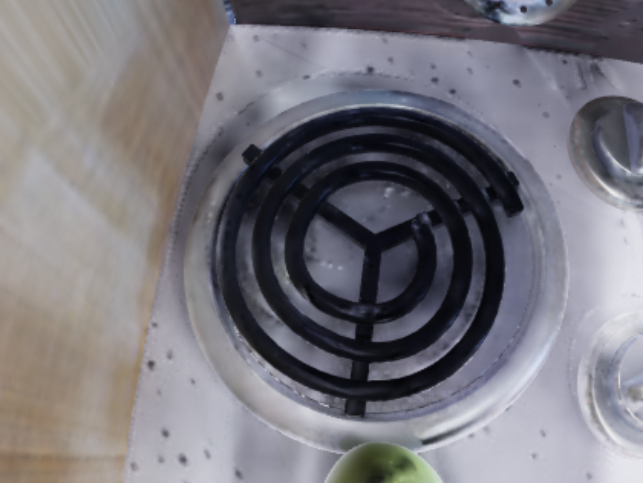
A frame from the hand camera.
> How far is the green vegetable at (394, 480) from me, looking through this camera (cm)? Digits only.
13.4
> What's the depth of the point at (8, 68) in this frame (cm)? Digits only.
10.0
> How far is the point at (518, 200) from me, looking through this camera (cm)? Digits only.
17.4
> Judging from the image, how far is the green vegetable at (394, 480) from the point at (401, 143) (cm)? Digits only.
11.1
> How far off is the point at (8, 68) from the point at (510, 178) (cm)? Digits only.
15.6
